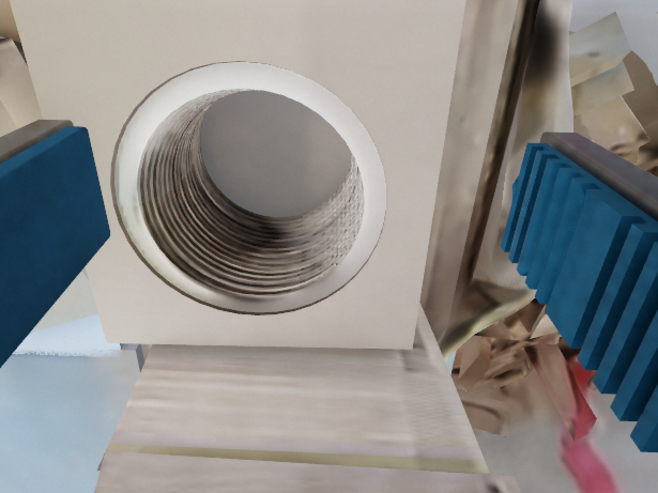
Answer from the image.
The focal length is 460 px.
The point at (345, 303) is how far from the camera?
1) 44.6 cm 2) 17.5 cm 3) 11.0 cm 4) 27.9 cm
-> 2)
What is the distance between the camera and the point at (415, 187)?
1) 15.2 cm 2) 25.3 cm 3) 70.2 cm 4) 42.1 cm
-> 1)
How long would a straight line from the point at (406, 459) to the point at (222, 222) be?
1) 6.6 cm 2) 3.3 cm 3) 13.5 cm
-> 3)
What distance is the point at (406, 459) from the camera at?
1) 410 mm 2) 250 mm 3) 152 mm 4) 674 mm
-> 3)
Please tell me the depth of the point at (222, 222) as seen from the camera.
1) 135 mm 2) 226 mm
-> 2)
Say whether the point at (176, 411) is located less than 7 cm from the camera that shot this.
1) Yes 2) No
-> 2)
